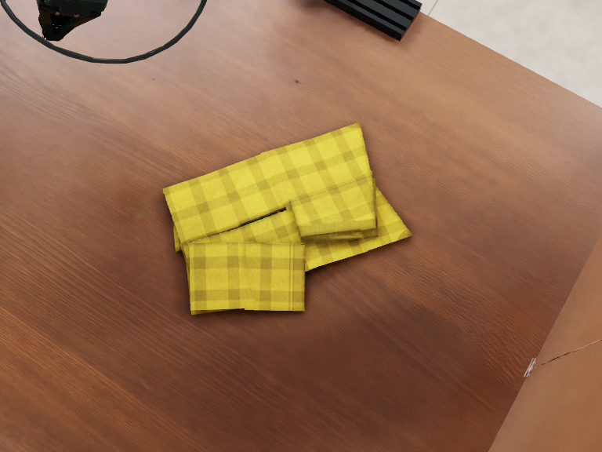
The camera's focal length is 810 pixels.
<question>Please compute the straight-line distance between pixel column 226, row 138 and pixel column 401, row 219. In cm, please.</question>
<answer>approx. 25.3 cm</answer>
<question>Depth estimate for pixel column 226, row 138, please. In cm, please.</question>
<answer>approx. 106.1 cm</answer>
<question>Looking at this photo, what's the depth of pixel column 364, row 83 in cm?</question>
<answer>approx. 110.0 cm</answer>
<question>Pixel column 506, row 168 is how far from the camera in cm?</question>
<answer>approx. 106.4 cm</answer>
<question>From this vantage point, how far off is pixel column 159, row 326 in cm?</question>
<answer>approx. 96.9 cm</answer>
<question>I'd like the distance from the camera to pixel column 401, row 219. In cm, please.</question>
<answer>approx. 103.2 cm</answer>
<question>Not the pixel distance, the real one: how far is pixel column 63, row 416 from pixel column 215, row 187 in cm?</question>
<answer>approx. 32.6 cm</answer>
<question>Please give distance of pixel column 364, row 83 from pixel column 159, row 326. In cm, please.</question>
<answer>approx. 42.7 cm</answer>
